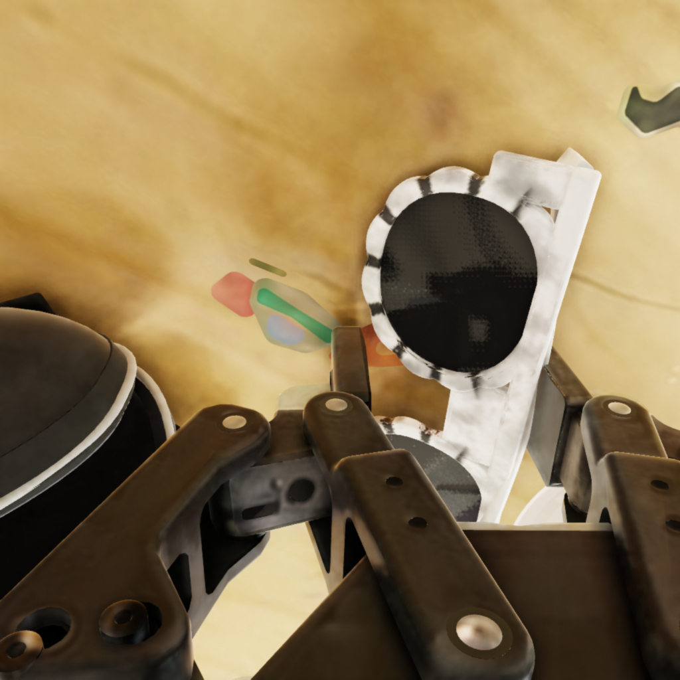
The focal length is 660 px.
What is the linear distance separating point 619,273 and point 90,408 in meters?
0.124

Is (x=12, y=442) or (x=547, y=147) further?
(x=547, y=147)

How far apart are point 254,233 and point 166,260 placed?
0.022 m

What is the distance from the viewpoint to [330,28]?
12.9cm

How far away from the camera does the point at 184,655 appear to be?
0.075 metres

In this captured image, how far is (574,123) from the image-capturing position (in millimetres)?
140

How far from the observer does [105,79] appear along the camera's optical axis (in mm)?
133

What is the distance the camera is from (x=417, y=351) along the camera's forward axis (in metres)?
0.154

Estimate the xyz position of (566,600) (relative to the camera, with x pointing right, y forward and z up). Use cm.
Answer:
(2.8, 8.3, -3.3)

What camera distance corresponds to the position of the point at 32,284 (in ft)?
0.520

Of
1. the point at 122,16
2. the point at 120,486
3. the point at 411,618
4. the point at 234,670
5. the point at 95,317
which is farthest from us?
the point at 234,670

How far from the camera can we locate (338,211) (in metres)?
0.150

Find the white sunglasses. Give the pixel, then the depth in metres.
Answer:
(467, 293), 0.143 metres

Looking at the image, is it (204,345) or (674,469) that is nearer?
(674,469)

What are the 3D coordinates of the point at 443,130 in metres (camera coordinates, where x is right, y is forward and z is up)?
(0.022, 0.140, 0.044)

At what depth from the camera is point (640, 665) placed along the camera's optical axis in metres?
0.074

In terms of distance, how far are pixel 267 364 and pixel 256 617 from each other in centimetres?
11.1

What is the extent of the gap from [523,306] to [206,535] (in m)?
0.078
